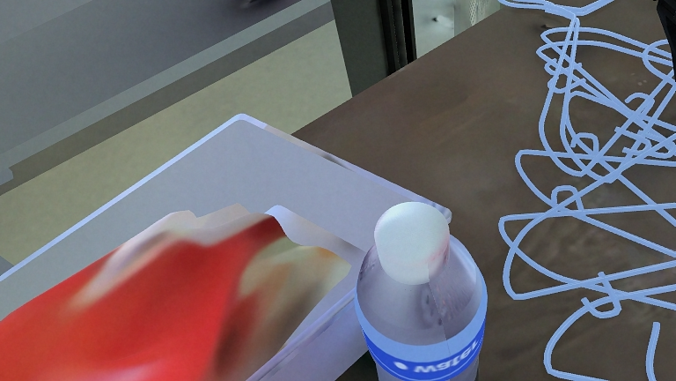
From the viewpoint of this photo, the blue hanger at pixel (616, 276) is 0.38 metres away.
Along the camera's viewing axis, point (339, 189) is 0.41 metres out.
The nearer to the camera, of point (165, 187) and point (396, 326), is point (396, 326).
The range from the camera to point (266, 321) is 0.33 metres.
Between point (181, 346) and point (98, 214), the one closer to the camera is point (181, 346).
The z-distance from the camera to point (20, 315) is 0.34 metres.
